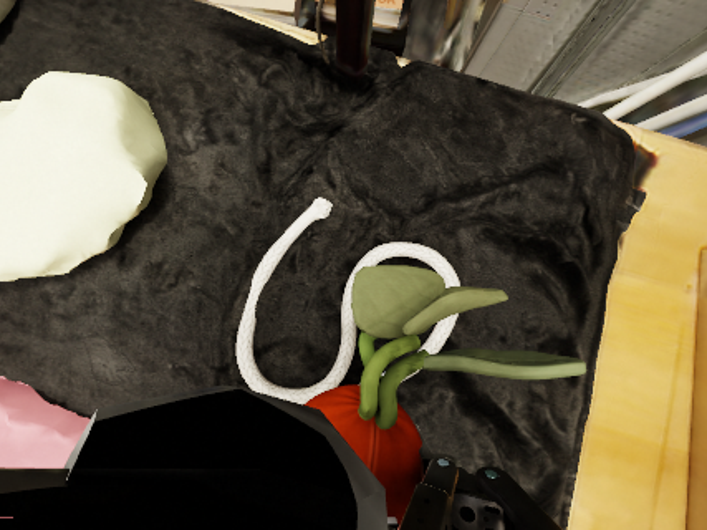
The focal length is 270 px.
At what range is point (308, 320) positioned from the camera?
0.825 feet

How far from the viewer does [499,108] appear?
274 millimetres

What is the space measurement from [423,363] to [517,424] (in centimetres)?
18.9

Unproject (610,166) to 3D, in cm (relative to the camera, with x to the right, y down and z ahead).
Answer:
(24.7, -9.6, 26.5)

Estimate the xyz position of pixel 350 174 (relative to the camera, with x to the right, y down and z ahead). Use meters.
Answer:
(-0.004, -0.088, 0.260)

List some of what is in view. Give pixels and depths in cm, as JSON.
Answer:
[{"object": "white rope", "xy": [431, 257], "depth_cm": 24.9}, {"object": "long white tube", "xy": [638, 98], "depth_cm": 65.1}]

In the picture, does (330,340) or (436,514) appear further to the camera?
(330,340)

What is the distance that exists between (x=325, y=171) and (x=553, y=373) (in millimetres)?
227

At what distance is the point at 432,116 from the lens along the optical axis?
27.2 cm

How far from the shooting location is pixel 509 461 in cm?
24.8

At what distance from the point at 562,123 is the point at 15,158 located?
46.1 cm

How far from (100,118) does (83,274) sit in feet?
0.467

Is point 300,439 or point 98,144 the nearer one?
point 300,439

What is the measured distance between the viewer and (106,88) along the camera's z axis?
0.683ft

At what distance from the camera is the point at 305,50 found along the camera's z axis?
0.262 metres

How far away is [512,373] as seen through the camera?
5.13 inches

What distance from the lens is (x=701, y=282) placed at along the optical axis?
0.272 m

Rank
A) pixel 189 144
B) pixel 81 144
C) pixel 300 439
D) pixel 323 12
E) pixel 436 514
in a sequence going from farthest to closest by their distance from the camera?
pixel 323 12 > pixel 189 144 > pixel 81 144 > pixel 436 514 > pixel 300 439
